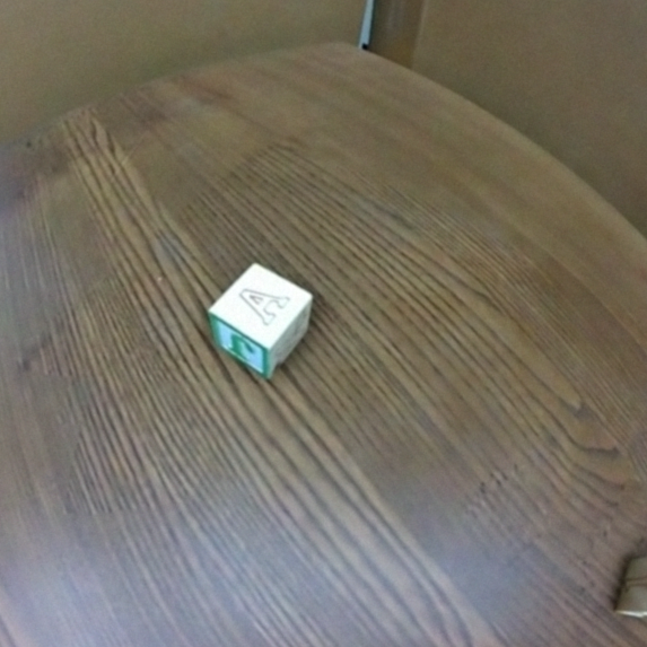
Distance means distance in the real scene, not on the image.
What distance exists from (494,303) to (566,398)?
0.068 m

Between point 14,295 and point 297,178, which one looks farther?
point 297,178

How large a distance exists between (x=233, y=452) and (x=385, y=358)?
80mm

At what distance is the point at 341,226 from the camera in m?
0.215

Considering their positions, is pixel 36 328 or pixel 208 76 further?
pixel 208 76

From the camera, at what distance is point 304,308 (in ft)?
0.485

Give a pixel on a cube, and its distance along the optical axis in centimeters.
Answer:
(270, 330), 13.8 centimeters

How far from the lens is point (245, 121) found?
275mm

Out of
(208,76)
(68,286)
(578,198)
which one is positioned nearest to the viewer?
(68,286)

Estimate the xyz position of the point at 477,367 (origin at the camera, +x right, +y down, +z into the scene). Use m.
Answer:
(0.077, 0.022, 0.176)

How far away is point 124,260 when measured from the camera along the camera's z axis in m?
0.184

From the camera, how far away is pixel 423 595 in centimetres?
11.8

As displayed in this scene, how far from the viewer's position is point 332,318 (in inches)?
7.09

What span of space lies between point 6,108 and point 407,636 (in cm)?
49.5

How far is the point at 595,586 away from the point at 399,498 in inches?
4.91

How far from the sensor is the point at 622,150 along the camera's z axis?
0.276m

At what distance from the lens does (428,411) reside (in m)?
0.161

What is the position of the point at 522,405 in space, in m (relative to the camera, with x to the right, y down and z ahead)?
(0.101, 0.041, 0.167)
